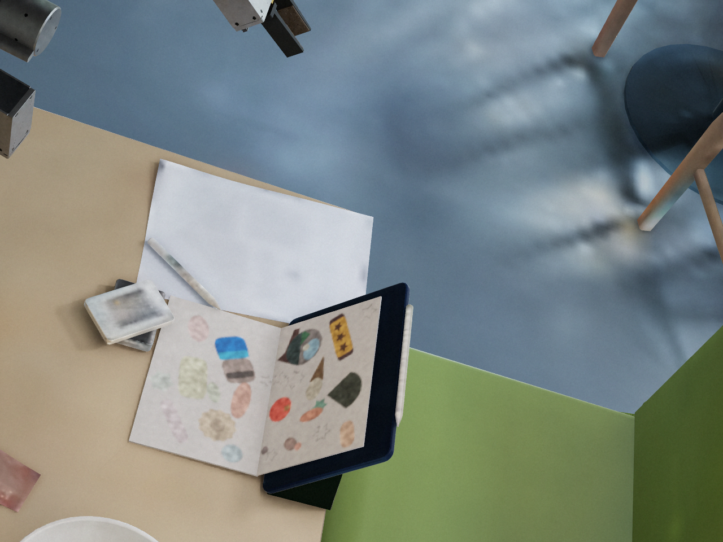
1. camera distance: the point at (715,138) less than the whitish-grey rounded rectangular slab seen at (145,300)? Answer yes or no.
No.
2. Which is nearer to the camera, would you say: the white stylus seen at (409,320) or the chair seen at (655,213)?
Looks like the white stylus.
3. What is the distance between the camera and the open booklet seen at (304,404)?
Somewhere near 1.94 m.
4. Which is farther out, the point at (713,126) or the point at (186,341)?
Probably the point at (713,126).
5. Is the point at (285,302) less than 5 m out from the lens? Answer yes or no.
Yes.
6. What is the distance between the camera and the whitish-grey pen seen at (208,299)?
It's about 2.04 m away.
